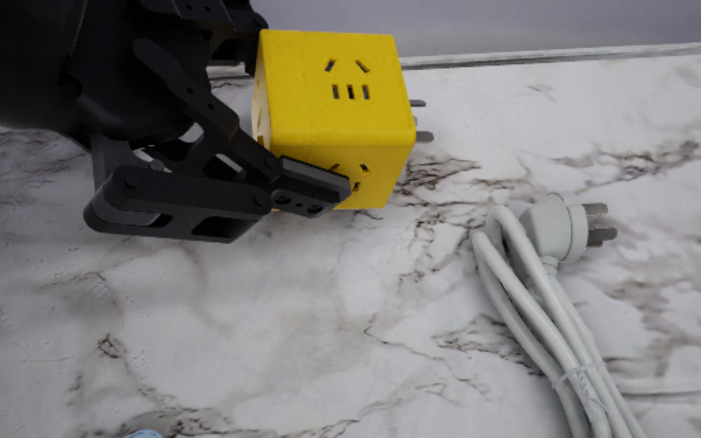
measured distance the spot at pixel (119, 7) to the yellow cube @ (374, 134)	10.5 cm.
camera range to the spot at pixel (67, 315)	29.4 cm.
distance camera to the yellow cube @ (374, 134)	25.1 cm.
more distant of the spot at pixel (568, 409) / the spot at pixel (674, 281)	The spot at pixel (674, 281).
